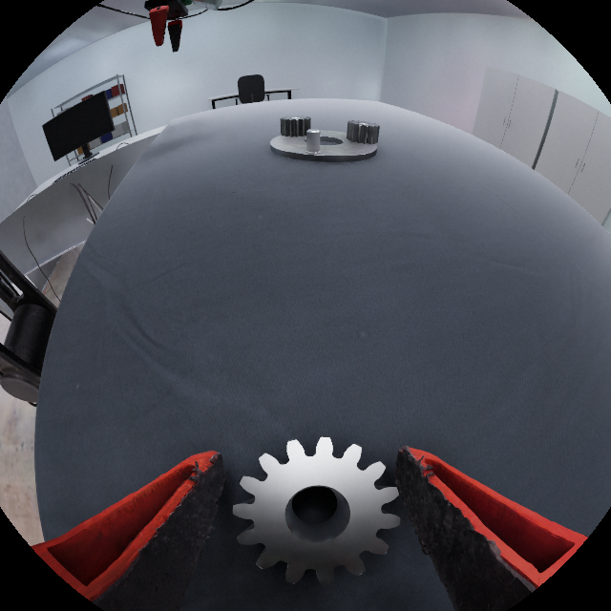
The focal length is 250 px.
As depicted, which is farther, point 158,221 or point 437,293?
point 158,221

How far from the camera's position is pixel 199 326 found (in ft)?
0.361

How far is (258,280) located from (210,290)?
26 millimetres

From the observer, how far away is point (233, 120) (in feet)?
1.493

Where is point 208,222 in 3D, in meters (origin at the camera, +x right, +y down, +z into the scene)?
(-0.069, -0.059, 0.165)

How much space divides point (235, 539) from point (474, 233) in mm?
232

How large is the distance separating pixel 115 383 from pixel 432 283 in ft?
0.557

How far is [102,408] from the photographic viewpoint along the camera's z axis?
0.081m

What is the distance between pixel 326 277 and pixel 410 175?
188 mm

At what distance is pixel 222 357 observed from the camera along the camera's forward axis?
101 millimetres

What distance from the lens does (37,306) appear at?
11.11 inches

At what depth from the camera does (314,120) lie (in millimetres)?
411

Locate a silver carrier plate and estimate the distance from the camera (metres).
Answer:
[349, 151], 0.245 metres

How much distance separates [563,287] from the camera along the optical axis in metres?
0.129

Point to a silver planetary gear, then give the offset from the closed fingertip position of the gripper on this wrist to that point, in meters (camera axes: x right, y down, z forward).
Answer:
(363, 501), offset (0.013, -0.004, -0.014)

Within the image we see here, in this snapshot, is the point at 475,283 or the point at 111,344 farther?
the point at 475,283

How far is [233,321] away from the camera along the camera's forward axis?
112 mm

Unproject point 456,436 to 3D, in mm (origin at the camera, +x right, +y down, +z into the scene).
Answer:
(59, 51, 77)

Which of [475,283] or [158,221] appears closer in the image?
[475,283]
